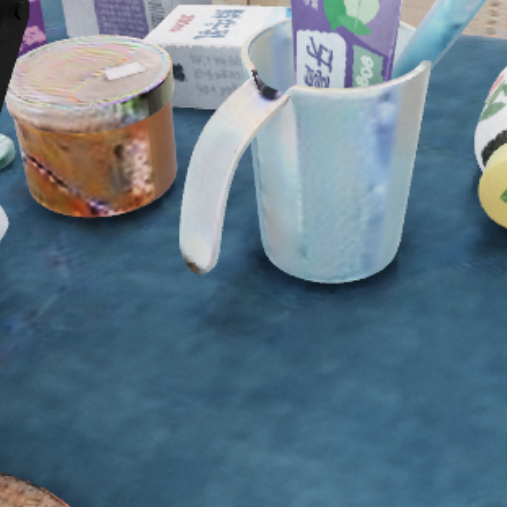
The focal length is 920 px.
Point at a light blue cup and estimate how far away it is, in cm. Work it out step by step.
Pixel: (315, 230)
Endpoints: (199, 138), (412, 175)
Apparent size = √((412 − 199)² + (175 − 138)²) = 216 px
Actual size ≈ 9.4 cm
Depth = focal length × actual size / apparent size = 920 × 9.4 / 216 = 40.0 cm
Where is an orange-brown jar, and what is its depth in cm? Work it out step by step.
Pixel: (74, 188)
Endpoints: (24, 171), (175, 153)
Apparent size = √((175 − 24)² + (171 − 153)²) = 152 px
Actual size ≈ 7.8 cm
Depth = focal length × actual size / apparent size = 920 × 7.8 / 152 = 47.2 cm
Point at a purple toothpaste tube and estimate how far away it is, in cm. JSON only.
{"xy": [361, 30], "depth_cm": 34.6}
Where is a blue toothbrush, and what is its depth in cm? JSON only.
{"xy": [450, 12], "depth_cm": 34.8}
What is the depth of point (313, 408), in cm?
36.1
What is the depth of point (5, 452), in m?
0.35
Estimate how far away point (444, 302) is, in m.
0.41
